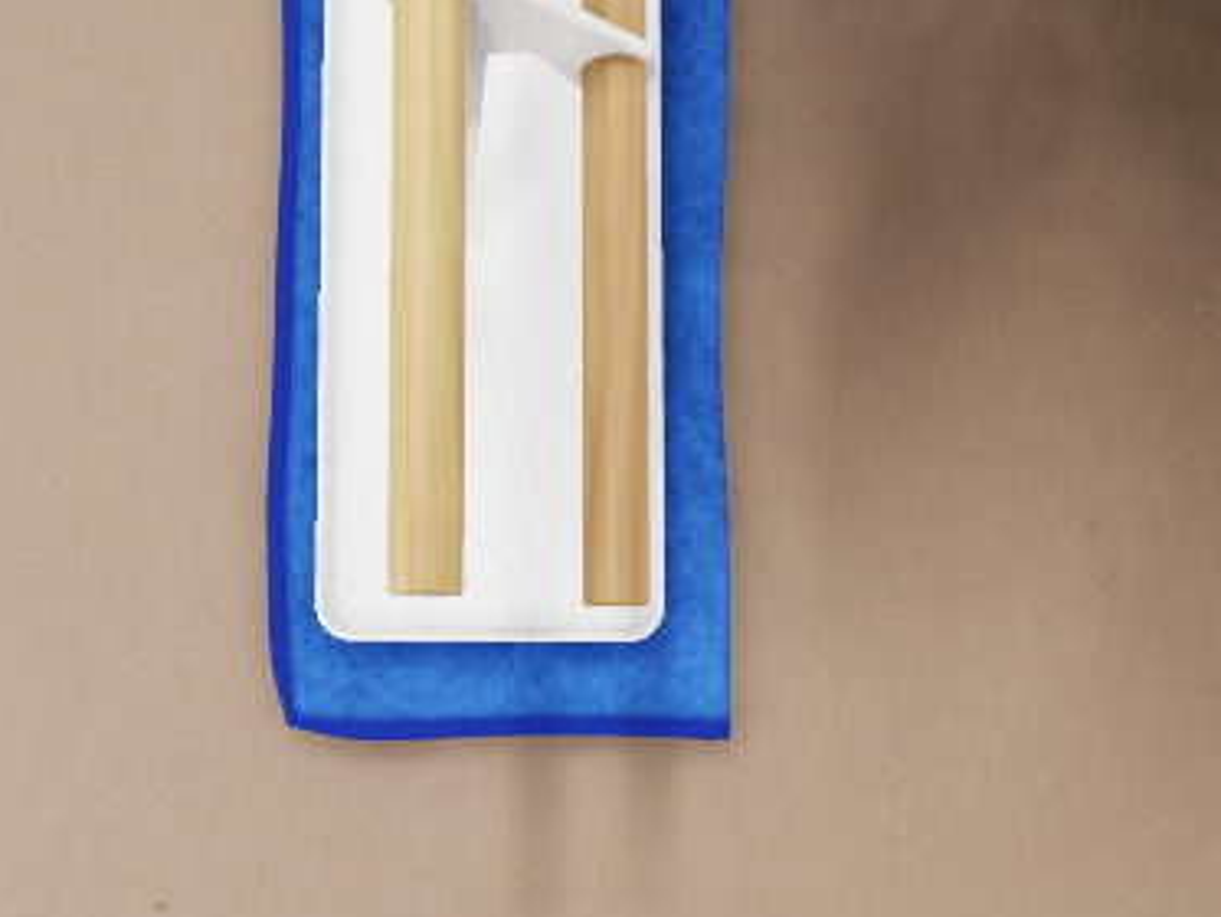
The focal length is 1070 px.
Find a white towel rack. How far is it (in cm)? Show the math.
Location: (486, 155)
Opposite edges: (321, 201), (661, 201)
Span in pixels = 661 - 321 = 340 px
Actual span ≈ 10.6 cm
Depth = focal length · actual span / span in pixels = 1070 · 10.6 / 340 = 33.4 cm
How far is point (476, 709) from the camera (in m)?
0.331
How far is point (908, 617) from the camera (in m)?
0.341
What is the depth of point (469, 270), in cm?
33.7
